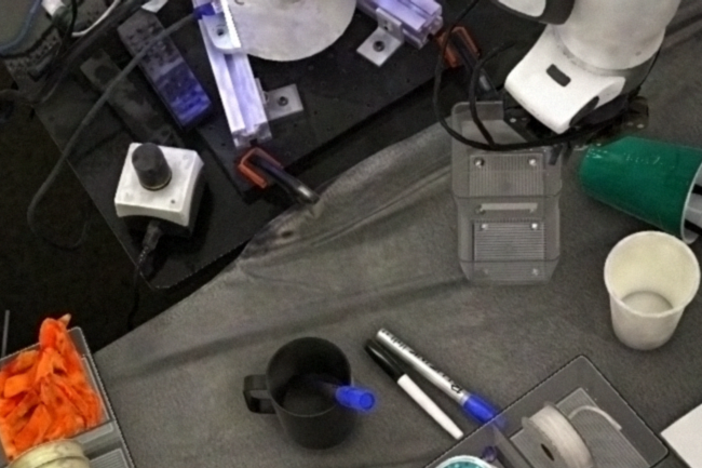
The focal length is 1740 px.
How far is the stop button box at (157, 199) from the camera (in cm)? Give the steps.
Actual span: about 10.8 cm
Edges: (145, 246), (171, 147)
Span in pixels = sqrt((171 - 145)^2 + (246 - 147)^2) = 102 px
Distance = focal length * actual span / span in pixels = 1740 * 10.8 / 102 = 184.2 cm
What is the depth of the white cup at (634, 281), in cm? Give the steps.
Actual span: about 8.3 cm
Edges: (604, 264), (683, 309)
Span in pixels = sqrt((683 - 604)^2 + (309 - 264)^2) = 91 px
Distance = focal length * actual span / span in pixels = 1740 * 8.3 / 91 = 158.7 cm
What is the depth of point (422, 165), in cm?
183.8
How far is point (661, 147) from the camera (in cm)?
172.6
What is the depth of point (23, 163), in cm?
279.0
